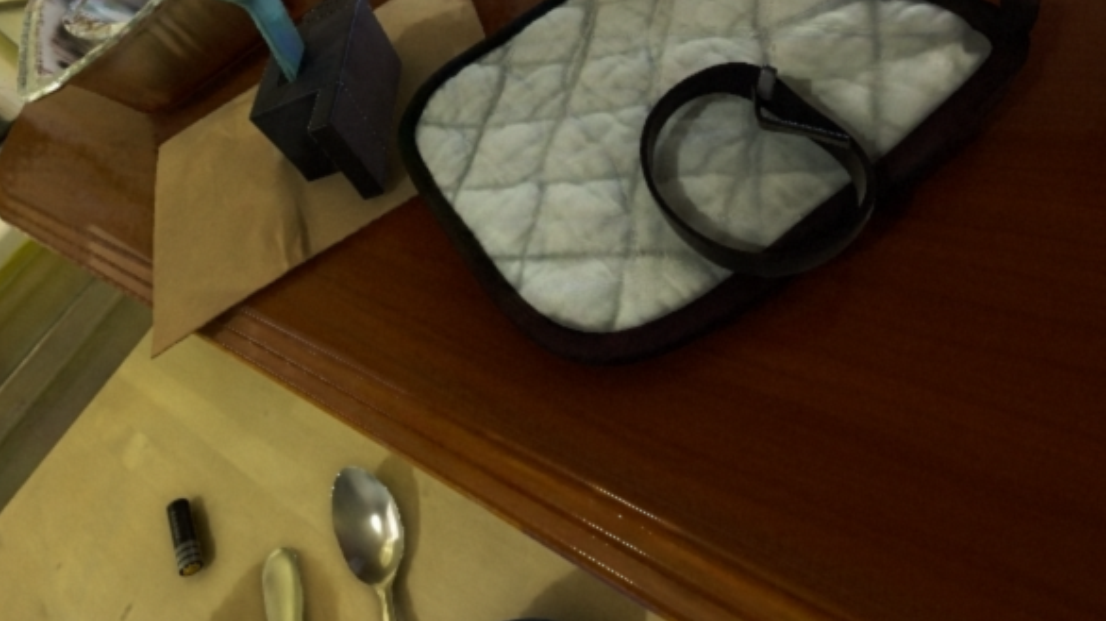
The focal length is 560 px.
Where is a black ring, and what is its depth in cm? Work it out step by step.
Location: (803, 117)
Edges: (664, 95), (838, 252)
Size in the image = √((838 − 664)² + (252 − 95)²) = 234 px
True size ≈ 6.6 cm
Distance = focal length × true size / size in the image = 560 × 6.6 / 234 = 15.8 cm
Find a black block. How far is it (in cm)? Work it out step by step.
Location: (338, 38)
Edges: (261, 79), (396, 97)
Size in the image = √((396 − 261)² + (97 − 79)²) = 136 px
True size ≈ 6.3 cm
Distance = focal length × true size / size in the image = 560 × 6.3 / 136 = 25.9 cm
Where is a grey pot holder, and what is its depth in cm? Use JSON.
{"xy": [550, 223], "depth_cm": 18.4}
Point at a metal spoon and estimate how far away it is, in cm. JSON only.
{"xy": [367, 533], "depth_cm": 32.5}
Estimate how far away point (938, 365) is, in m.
0.136
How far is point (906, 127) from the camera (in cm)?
15.5
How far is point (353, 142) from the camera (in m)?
0.228
